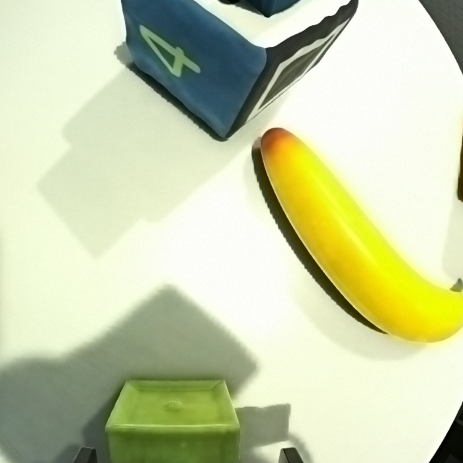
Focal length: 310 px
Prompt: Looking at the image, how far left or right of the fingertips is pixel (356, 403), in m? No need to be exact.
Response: I'd say 0.11 m right.

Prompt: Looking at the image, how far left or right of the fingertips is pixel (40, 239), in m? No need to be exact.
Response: I'd say 0.08 m left.

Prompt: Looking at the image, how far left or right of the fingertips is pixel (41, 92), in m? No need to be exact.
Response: I'd say 0.09 m left.

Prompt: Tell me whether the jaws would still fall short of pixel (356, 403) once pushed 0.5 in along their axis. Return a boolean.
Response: true

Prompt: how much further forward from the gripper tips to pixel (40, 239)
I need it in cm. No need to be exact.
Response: 3 cm or so.

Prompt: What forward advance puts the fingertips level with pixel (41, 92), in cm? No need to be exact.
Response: 3 cm in the pointing direction.

